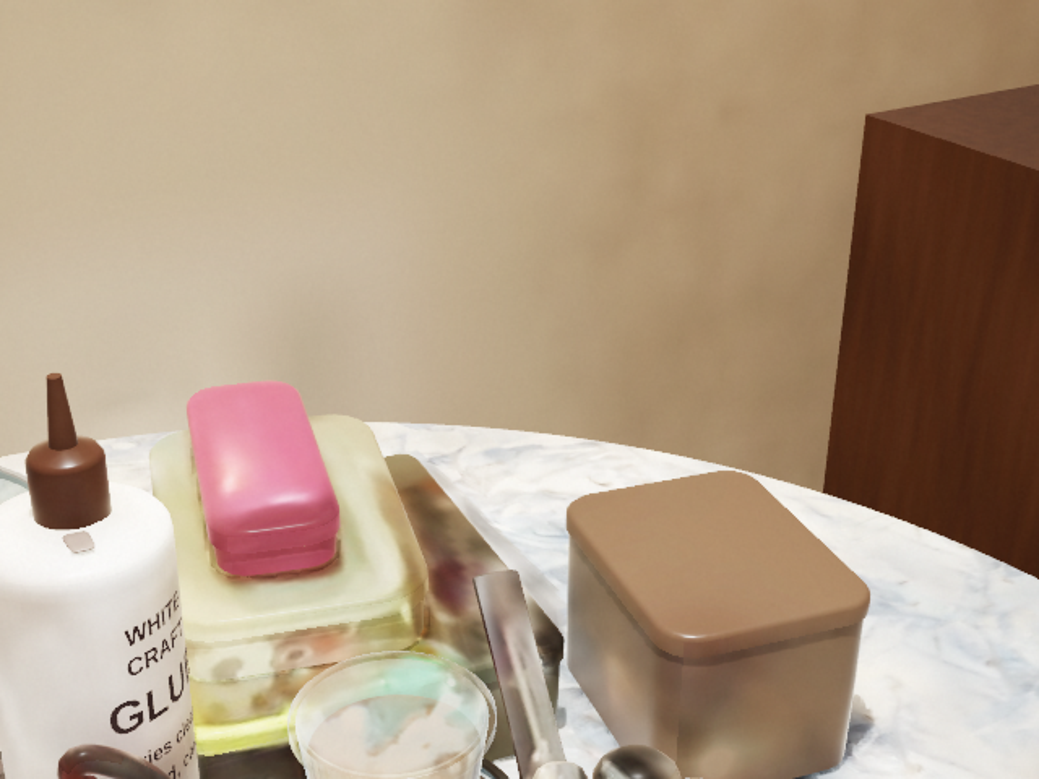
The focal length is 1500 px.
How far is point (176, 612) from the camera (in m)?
0.627
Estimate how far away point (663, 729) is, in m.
0.763
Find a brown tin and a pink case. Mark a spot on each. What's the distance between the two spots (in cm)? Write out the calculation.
Brown tin: at (664, 567), depth ≈ 78.8 cm
Pink case: at (265, 427), depth ≈ 86.1 cm
Difference in the image plane ≈ 23.4 cm
Depth difference = 86.1 − 78.8 = 7.3 cm
Distance = √(difference in the image plane² + depth difference²) = √(23.4² + 7.3²) = 24.5 cm
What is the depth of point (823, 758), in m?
0.802
